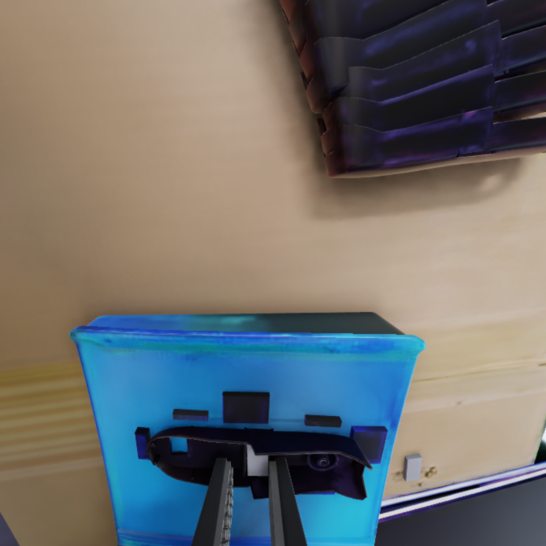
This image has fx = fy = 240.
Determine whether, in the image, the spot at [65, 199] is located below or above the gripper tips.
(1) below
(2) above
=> (2) above
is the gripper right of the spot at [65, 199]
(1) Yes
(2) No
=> (1) Yes
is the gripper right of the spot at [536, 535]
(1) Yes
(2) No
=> (2) No
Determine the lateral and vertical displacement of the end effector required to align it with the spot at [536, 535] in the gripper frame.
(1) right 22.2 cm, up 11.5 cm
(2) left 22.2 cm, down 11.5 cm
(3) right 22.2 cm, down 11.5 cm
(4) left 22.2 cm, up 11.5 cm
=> (3) right 22.2 cm, down 11.5 cm
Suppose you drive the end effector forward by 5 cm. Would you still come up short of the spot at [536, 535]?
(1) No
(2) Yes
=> (2) Yes
